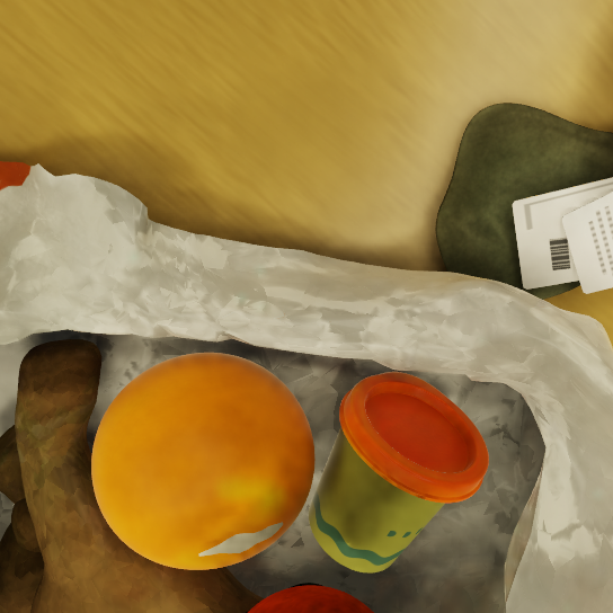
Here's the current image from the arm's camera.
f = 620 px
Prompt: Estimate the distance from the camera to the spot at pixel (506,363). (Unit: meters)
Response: That's 0.19 meters.

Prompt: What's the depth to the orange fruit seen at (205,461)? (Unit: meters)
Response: Roughly 0.17 meters from the viewpoint.

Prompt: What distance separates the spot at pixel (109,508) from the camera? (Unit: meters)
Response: Its depth is about 0.18 meters.

